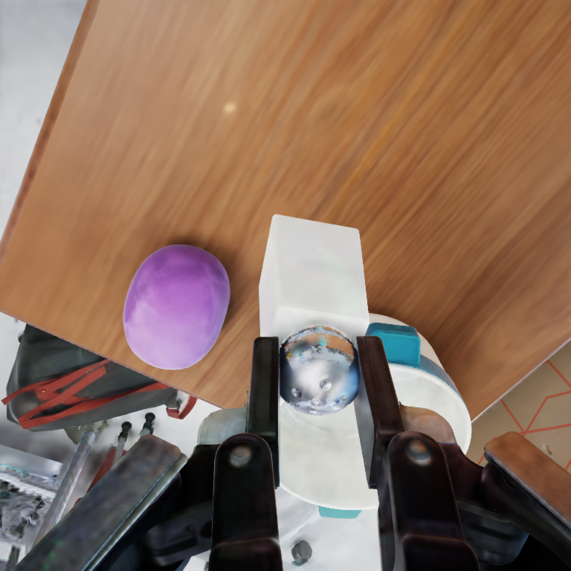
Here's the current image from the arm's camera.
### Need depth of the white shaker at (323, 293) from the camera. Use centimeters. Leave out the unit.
14.2

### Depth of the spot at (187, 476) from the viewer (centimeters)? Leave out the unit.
9.8

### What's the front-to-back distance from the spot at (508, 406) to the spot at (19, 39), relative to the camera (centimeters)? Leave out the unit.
50.6

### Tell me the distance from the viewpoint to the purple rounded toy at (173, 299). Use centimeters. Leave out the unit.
22.9

